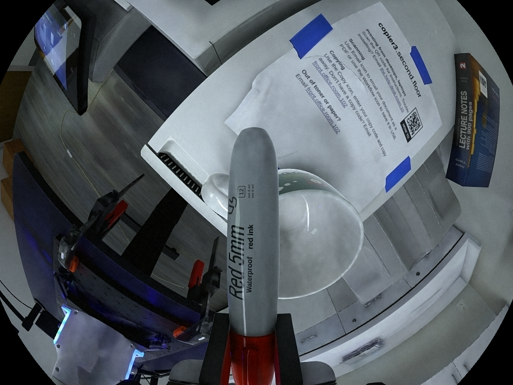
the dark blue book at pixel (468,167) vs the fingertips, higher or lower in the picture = higher
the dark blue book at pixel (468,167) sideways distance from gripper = right 14.4 inches
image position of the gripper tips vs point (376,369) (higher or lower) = higher
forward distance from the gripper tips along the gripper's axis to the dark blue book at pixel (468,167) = 4.9 inches
